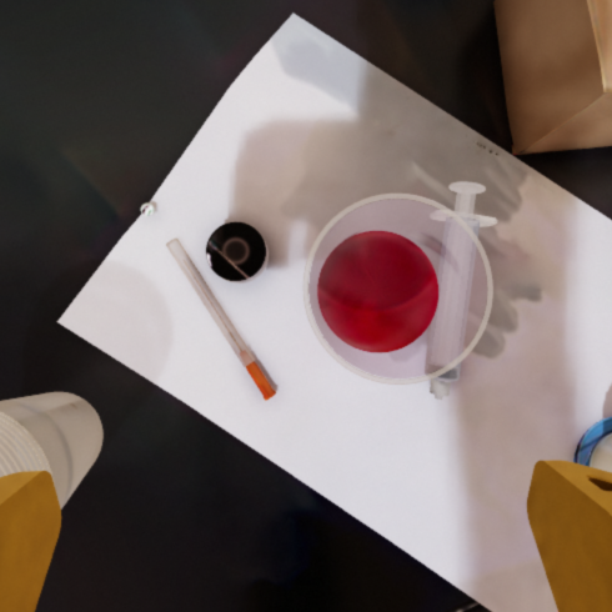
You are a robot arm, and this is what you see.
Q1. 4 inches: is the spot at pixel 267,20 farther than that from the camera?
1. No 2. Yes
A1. 2.

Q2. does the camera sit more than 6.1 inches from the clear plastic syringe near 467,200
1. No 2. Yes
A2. 2.

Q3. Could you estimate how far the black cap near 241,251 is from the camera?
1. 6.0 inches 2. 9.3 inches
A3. 2.

